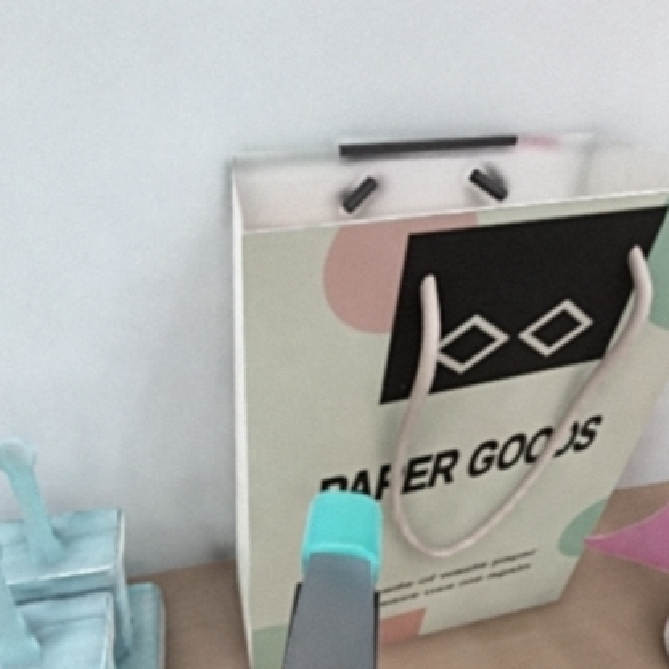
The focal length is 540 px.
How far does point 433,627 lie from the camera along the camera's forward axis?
27.6 cm

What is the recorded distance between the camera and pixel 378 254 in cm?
13.6

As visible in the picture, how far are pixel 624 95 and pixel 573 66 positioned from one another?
0.032 metres

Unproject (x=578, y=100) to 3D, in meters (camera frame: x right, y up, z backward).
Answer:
(0.104, 0.099, -0.258)

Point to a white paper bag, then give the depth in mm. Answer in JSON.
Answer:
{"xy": [447, 401], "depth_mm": 180}

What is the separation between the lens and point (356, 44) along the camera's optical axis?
0.221 meters

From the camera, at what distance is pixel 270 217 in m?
0.233

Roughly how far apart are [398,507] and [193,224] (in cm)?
14.2

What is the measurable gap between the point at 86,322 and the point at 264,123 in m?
0.114

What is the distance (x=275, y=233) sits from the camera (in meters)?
0.121

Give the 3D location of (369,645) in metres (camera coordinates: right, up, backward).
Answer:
(0.004, -0.045, -0.072)

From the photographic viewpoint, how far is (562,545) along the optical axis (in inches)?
10.67

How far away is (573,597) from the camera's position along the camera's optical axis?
1.002ft

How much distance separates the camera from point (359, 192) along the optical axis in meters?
0.230

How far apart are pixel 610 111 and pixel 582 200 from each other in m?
0.135
